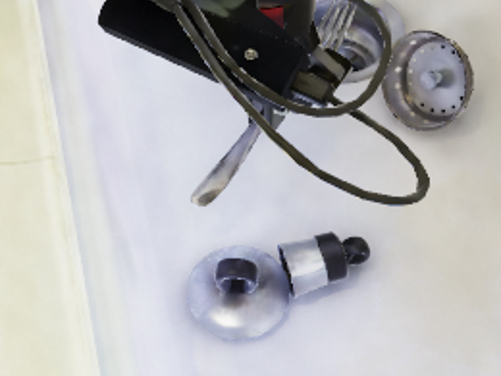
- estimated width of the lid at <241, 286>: 2.9 inches
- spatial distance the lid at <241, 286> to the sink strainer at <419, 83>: 9.1 inches
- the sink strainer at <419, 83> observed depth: 32.9 inches
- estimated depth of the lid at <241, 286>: 29.3 inches
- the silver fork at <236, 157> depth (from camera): 30.5 inches
